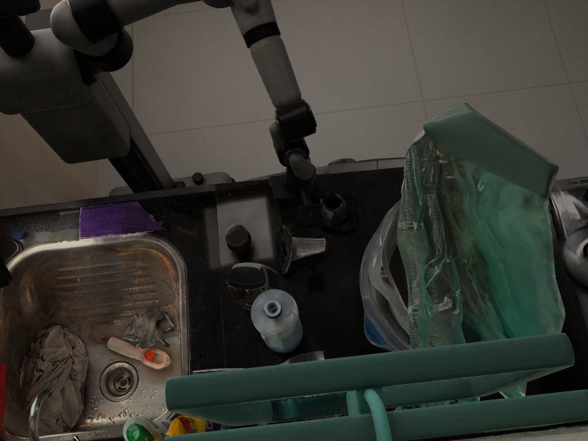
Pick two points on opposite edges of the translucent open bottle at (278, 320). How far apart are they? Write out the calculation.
True size: about 8.1 cm
Opposite edges: (255, 326), (298, 316)
Size in the image = sqrt((298 - 255)^2 + (326 - 316)^2) = 44 px
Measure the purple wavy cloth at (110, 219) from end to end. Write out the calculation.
True size: about 17.6 cm
Opposite edges: (79, 223), (152, 215)
Size in the image = sqrt((152 - 79)^2 + (223 - 215)^2) = 73 px
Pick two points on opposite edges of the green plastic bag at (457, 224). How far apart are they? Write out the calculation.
True size: about 23.3 cm
Opposite edges: (397, 227), (550, 220)
Size in the image = sqrt((550 - 397)^2 + (227 - 220)^2) = 153 px
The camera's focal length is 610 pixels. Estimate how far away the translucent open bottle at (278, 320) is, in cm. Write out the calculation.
Distance from the camera = focal length * true size / size in the image = 610 * 8.1 / 44 = 112.3 cm
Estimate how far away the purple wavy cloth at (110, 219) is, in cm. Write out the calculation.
Distance from the camera = focal length * true size / size in the image = 610 * 17.6 / 73 = 147.1 cm
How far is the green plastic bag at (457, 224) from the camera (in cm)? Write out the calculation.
Distance from the camera = focal length * true size / size in the image = 610 * 23.3 / 153 = 92.9 cm
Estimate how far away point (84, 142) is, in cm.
141.0
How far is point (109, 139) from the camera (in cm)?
141.6
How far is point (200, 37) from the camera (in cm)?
276.5
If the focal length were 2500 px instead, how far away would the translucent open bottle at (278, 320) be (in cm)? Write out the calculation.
Distance from the camera = focal length * true size / size in the image = 2500 * 8.1 / 44 = 460.2 cm
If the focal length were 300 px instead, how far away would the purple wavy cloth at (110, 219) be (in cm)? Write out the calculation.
Distance from the camera = focal length * true size / size in the image = 300 * 17.6 / 73 = 72.3 cm
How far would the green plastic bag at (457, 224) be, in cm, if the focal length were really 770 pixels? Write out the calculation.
Distance from the camera = focal length * true size / size in the image = 770 * 23.3 / 153 = 117.3 cm
